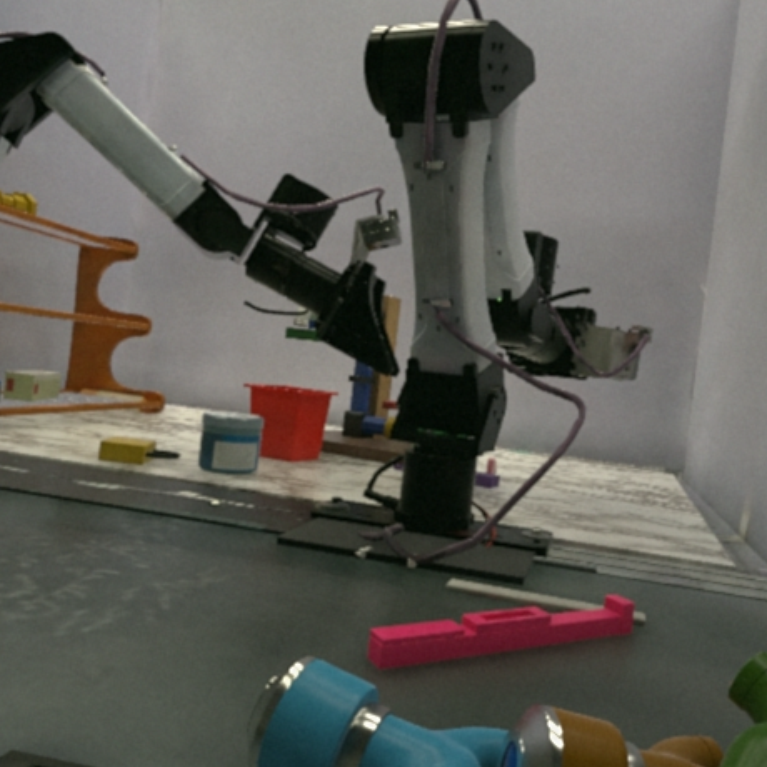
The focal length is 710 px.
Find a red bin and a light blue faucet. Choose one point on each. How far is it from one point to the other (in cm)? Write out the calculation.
Red bin: pixel (300, 424), depth ~ 91.0 cm
Light blue faucet: pixel (324, 722), depth ~ 21.0 cm
Gap across the image ~ 18.2 cm
Depth gap = 91.0 - 21.0 = 70.0 cm
Straight-line distance = sqrt(gap across the image**2 + depth gap**2) = sqrt(18.2**2 + 70.0**2) = 72.3 cm
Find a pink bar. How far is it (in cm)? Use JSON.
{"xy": [487, 637], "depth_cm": 35.6}
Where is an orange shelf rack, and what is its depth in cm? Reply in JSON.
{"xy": [95, 382], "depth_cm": 129.5}
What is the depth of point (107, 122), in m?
0.75
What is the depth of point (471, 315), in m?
0.57
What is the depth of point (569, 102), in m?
1.37
